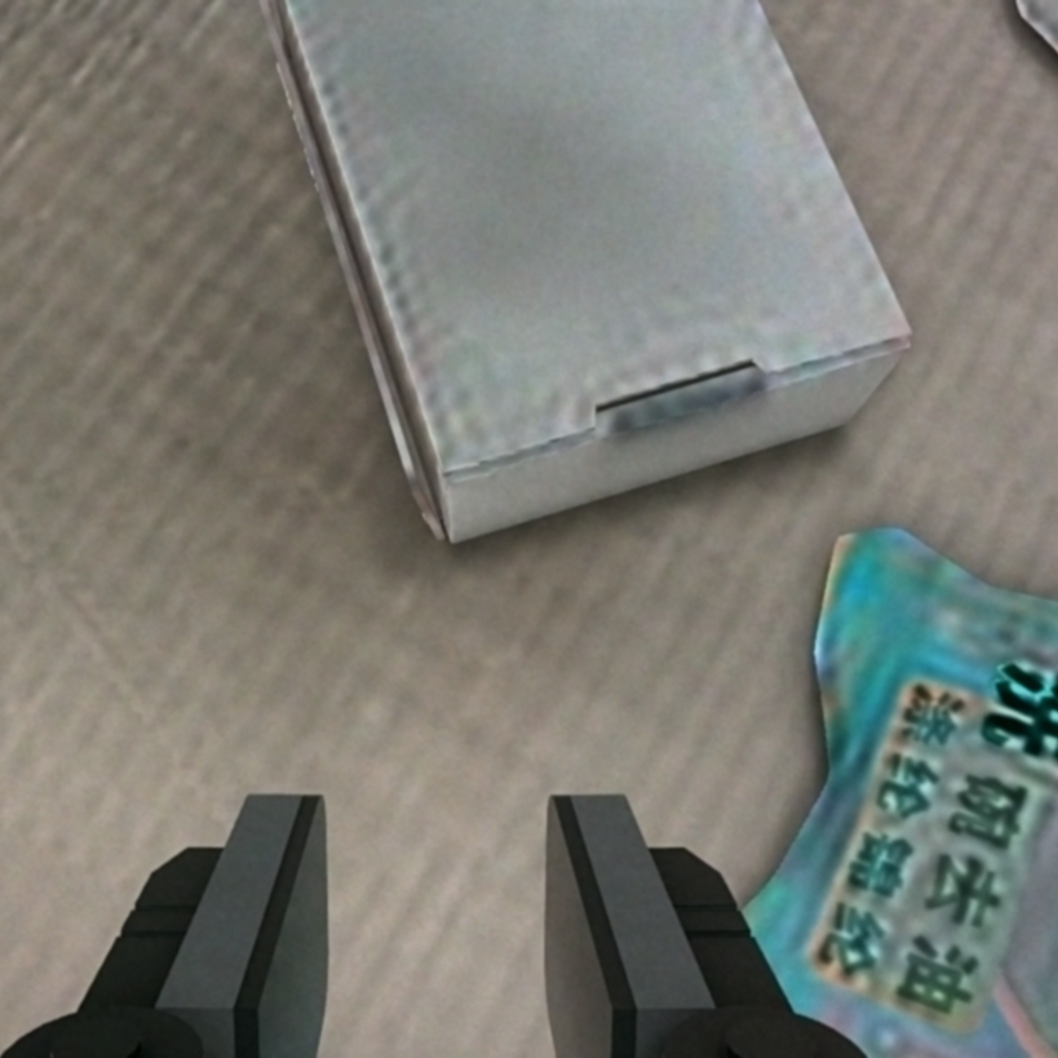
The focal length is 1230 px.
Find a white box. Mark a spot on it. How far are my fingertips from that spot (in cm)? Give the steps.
Where the fingertips would meet: pixel (435, 925), depth ≈ 11.0 cm
White box: pixel (513, 295), depth ≈ 23.0 cm
Forward = object depth - fingertip depth = 23.0 - 11.0 = 12.0 cm
Right of the fingertips ≈ 1.4 cm
Down from the fingertips ≈ -7.9 cm
Distance = √(forward² + right² + down²) = √(12.0² + 1.4² + (-7.9)²) = 14.4 cm
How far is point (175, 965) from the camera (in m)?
0.083
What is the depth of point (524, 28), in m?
0.249
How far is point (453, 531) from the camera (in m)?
0.248
